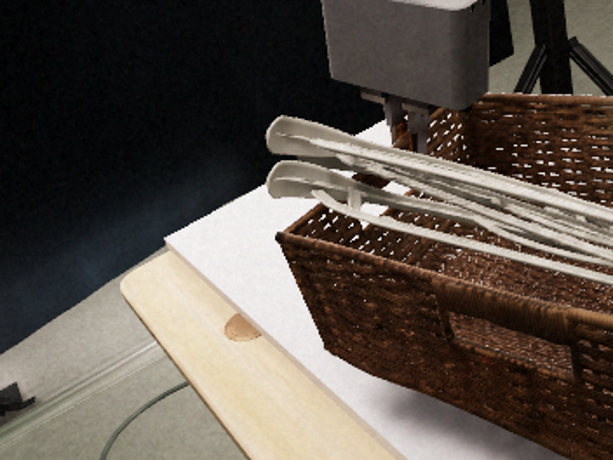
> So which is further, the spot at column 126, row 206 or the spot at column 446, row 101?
The spot at column 126, row 206 is farther.
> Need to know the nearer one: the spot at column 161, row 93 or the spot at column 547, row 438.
The spot at column 547, row 438 is in front.
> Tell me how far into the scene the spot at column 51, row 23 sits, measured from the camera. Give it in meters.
It's 1.92 m away.
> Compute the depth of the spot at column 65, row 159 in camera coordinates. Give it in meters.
It's roughly 2.06 m from the lens.
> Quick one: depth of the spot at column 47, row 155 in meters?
I'd estimate 2.03 m.
